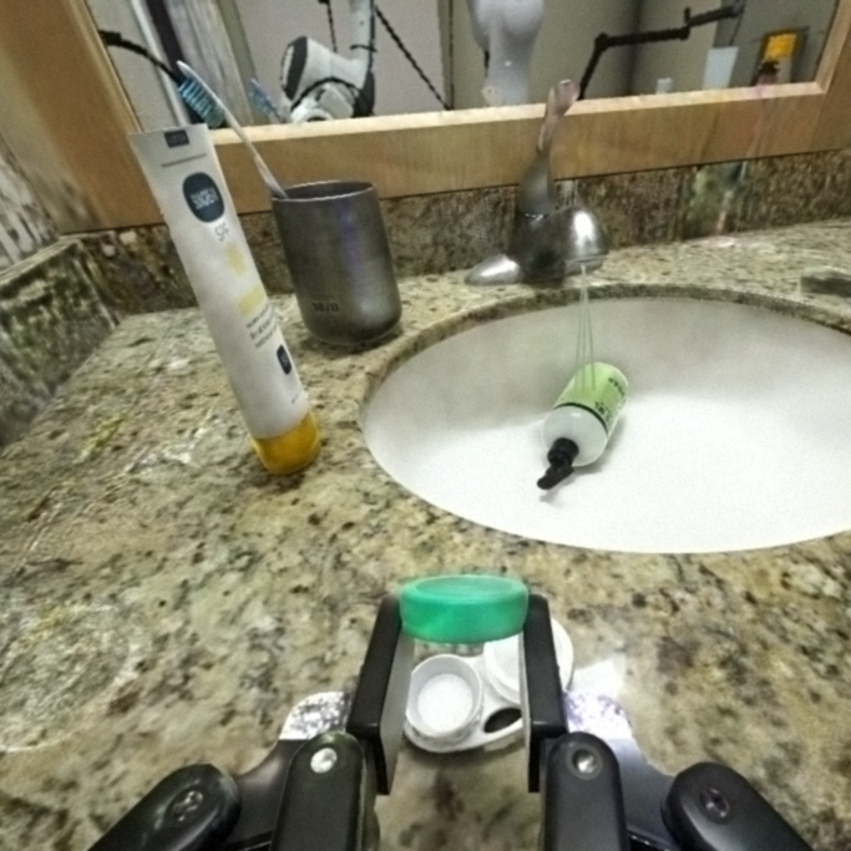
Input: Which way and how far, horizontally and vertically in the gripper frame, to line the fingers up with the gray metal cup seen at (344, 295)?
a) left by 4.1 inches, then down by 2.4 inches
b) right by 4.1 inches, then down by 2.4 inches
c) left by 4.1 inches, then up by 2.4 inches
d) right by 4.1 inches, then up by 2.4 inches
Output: c
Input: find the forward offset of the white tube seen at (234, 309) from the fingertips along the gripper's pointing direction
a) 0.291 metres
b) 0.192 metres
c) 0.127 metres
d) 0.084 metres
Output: c
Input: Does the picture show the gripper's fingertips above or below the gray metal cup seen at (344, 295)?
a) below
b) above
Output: a
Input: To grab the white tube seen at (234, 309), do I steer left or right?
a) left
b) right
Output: a
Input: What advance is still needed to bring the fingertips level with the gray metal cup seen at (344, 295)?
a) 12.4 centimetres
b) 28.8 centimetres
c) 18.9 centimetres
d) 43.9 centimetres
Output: b
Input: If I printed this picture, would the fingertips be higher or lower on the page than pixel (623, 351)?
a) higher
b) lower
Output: b
